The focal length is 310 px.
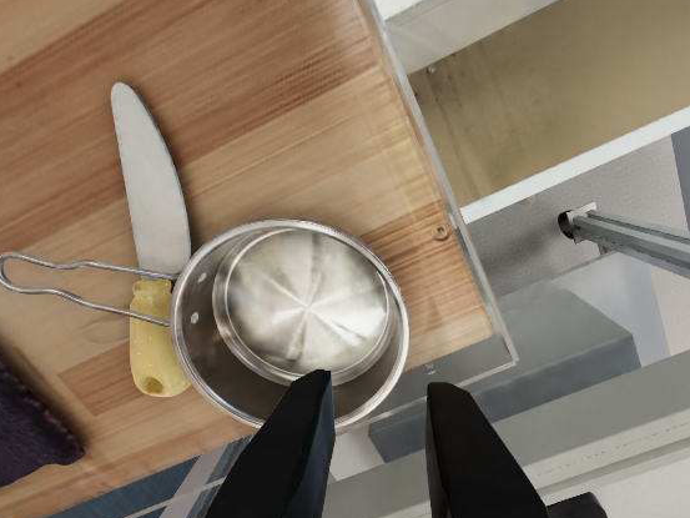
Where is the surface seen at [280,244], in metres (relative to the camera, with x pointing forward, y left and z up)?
(0.148, 0.026, 0.007)

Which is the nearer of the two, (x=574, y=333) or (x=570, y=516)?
(x=570, y=516)

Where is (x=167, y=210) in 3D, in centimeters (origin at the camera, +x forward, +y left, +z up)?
(14.7, 7.2, 2.1)

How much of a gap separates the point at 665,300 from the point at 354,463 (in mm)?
781

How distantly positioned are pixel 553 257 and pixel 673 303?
1.051ft

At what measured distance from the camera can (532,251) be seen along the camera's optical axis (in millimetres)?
622

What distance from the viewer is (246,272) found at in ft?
0.509

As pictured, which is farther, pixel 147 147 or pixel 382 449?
pixel 382 449

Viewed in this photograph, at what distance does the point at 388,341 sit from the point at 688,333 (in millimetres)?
944

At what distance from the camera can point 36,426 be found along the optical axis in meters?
0.187

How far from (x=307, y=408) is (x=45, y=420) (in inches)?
7.33

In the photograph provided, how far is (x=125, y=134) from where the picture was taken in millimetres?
142

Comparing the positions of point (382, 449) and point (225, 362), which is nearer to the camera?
point (225, 362)

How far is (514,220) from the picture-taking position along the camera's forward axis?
60.9 centimetres

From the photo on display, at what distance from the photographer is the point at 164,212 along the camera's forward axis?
0.483 ft

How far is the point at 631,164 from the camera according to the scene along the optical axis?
0.539m

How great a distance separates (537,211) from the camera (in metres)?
0.596
